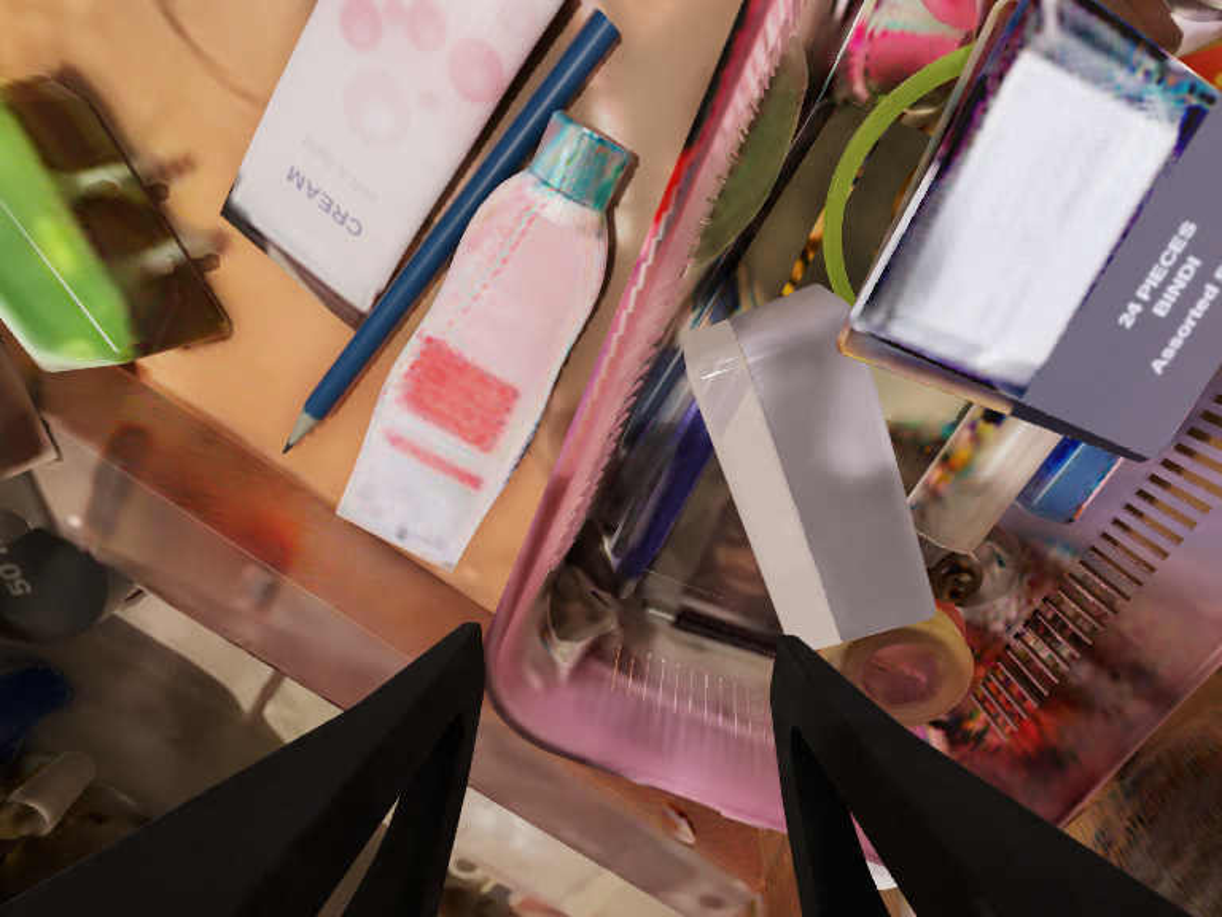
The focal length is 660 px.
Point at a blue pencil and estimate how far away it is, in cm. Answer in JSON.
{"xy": [556, 99], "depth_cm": 15.7}
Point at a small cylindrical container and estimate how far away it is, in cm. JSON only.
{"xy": [34, 803], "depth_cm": 25.6}
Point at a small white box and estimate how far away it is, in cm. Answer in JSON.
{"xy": [845, 470], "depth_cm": 14.8}
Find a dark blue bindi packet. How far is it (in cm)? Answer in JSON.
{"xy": [1065, 120], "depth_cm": 12.1}
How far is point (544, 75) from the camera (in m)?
0.159
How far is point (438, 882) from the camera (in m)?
0.095
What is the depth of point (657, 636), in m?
0.201
